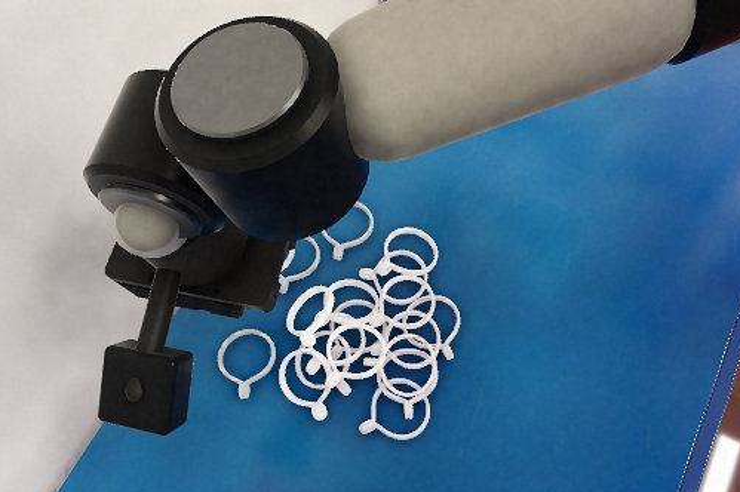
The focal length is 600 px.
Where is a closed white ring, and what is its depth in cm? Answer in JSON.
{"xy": [332, 378], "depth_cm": 42.8}
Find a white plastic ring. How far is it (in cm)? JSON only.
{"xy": [230, 338], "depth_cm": 47.5}
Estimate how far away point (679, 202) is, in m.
0.487
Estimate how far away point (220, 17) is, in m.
0.408
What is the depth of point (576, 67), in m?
0.202
